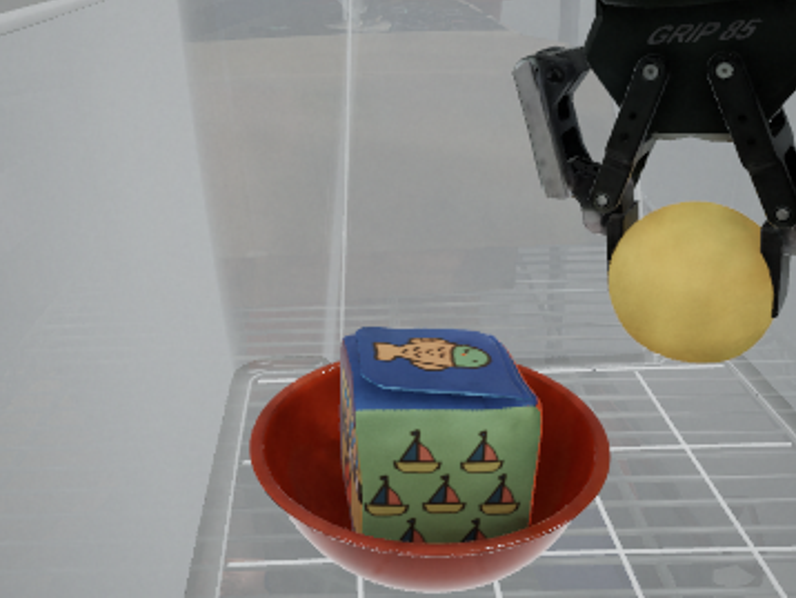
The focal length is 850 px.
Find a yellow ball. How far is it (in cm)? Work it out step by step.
Location: (665, 305)
Endpoints: (684, 200), (695, 364)
Span in pixels = √((695 − 684)² + (364 − 200)²) = 164 px
Actual span ≈ 6.5 cm
Distance from the camera = focal length × actual span / span in pixels = 850 × 6.5 / 164 = 33.7 cm
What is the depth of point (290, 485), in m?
0.397
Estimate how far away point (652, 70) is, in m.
0.313
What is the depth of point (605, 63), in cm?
32.9
